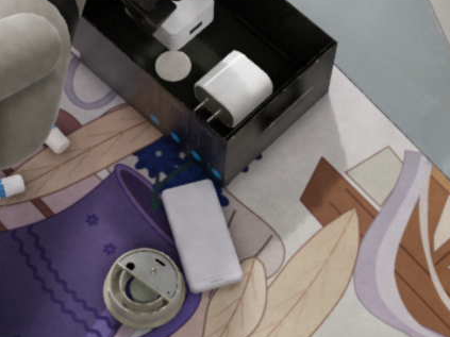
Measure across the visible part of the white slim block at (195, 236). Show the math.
Physical size ~ 3.9 cm
Opposite edges: (175, 243), (227, 227)
Size in the image = sqrt((227 - 175)**2 + (243 - 227)**2) = 54 px
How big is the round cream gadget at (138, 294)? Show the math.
Physical size ~ 5.7 cm
Opposite edges: (115, 318), (173, 260)
Size in the image = sqrt((173 - 115)**2 + (318 - 260)**2) = 82 px
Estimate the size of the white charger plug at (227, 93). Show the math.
Physical size ~ 4.9 cm
Opposite edges: (209, 110), (257, 67)
Size in the image = sqrt((257 - 209)**2 + (110 - 67)**2) = 64 px
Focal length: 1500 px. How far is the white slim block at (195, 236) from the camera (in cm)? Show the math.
Depth = focal length * physical size / size in the image = 1500 * 3.9 / 54 = 108.3 cm
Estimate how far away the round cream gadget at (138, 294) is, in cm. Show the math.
Depth = focal length * physical size / size in the image = 1500 * 5.7 / 82 = 104.3 cm
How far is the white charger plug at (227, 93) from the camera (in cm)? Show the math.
Depth = focal length * physical size / size in the image = 1500 * 4.9 / 64 = 114.8 cm
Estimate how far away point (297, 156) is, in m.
1.11
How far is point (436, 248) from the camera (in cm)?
108.8
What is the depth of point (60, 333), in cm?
103.7
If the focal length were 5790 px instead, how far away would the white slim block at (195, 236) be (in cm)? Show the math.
Depth = focal length * physical size / size in the image = 5790 * 3.9 / 54 = 418.2 cm
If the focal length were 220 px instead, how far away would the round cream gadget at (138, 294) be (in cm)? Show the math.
Depth = focal length * physical size / size in the image = 220 * 5.7 / 82 = 15.3 cm
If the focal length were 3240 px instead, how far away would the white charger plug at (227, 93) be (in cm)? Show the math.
Depth = focal length * physical size / size in the image = 3240 * 4.9 / 64 = 248.1 cm
